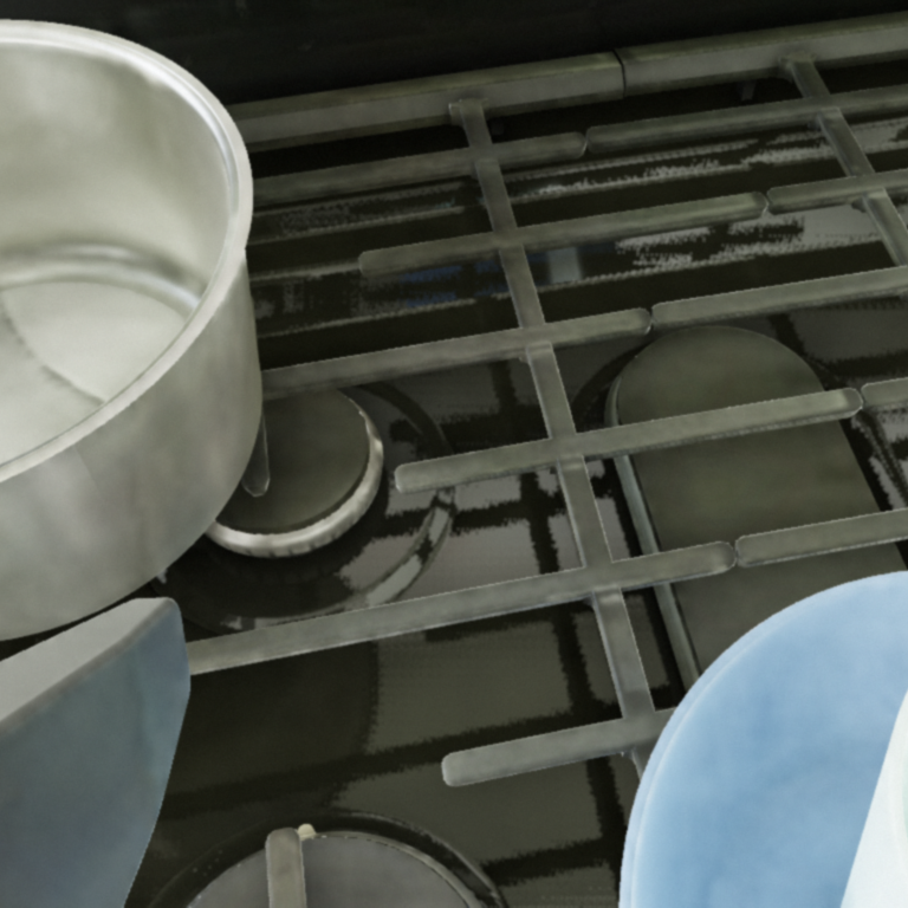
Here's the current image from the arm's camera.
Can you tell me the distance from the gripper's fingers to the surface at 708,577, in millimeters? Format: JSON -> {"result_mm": 287}
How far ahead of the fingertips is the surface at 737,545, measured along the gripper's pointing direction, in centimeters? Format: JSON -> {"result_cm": 23.0}
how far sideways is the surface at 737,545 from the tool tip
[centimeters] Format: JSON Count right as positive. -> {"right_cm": 6.3}
